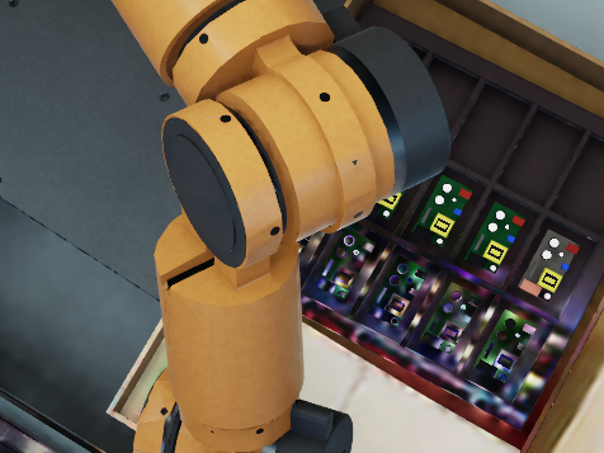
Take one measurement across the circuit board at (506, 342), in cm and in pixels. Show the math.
Real size ~ 7.5 cm
Endpoints: (488, 376), (521, 317)
Size in the image = sqrt((521 - 488)**2 + (376 - 317)**2) = 68 px
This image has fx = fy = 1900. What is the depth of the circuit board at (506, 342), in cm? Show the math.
Distance = focal length * real size / size in the image = 1900 * 7.5 / 68 = 209.6 cm
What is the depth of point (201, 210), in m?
1.373
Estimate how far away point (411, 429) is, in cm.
206.5
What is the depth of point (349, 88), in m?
1.356
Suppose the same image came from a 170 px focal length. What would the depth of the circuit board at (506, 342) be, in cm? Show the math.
Distance = focal length * real size / size in the image = 170 * 7.5 / 68 = 18.8 cm
